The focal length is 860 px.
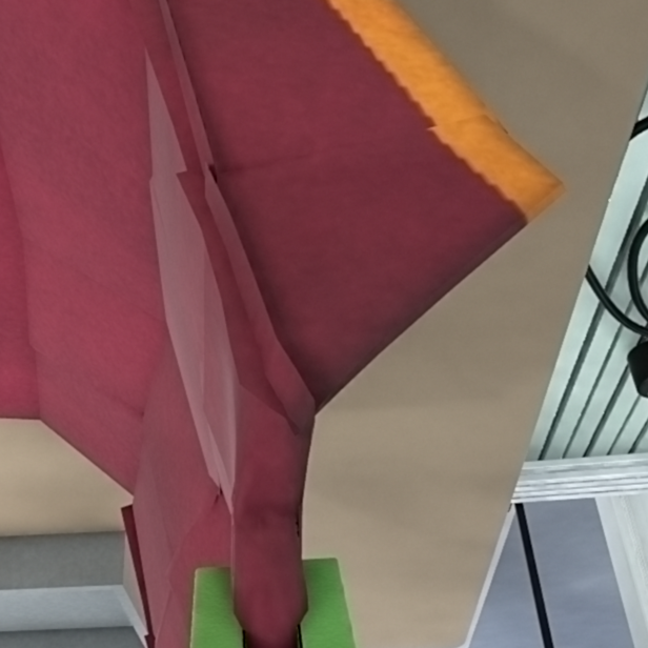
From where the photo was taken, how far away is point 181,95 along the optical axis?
175mm

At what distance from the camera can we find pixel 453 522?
59.8cm

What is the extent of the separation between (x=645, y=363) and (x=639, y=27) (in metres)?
0.388

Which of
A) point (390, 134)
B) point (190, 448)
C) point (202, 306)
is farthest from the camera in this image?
point (190, 448)

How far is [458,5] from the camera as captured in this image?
277mm

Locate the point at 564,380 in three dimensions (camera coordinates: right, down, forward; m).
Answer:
(0.187, 0.045, 0.693)

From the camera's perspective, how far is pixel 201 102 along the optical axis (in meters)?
0.174

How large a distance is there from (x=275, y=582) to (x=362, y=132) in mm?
91

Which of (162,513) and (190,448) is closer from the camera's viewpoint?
(190,448)

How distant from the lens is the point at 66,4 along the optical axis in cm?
23.0

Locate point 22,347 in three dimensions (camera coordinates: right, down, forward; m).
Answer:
(-0.140, 0.011, 0.390)

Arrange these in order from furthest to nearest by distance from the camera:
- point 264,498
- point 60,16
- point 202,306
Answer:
point 60,16 → point 202,306 → point 264,498

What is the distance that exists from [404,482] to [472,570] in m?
0.178

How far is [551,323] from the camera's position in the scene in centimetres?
41.6

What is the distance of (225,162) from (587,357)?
54.9 cm

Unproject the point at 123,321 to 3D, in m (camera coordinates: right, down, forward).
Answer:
(-0.078, -0.001, 0.333)

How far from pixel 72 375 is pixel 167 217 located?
0.174m

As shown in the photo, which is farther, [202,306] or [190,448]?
[190,448]

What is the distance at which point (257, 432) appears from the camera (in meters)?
0.140

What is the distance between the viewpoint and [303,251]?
0.155m

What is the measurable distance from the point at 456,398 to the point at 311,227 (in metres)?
0.319

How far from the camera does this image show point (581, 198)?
35.0 centimetres

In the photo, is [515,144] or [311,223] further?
[515,144]
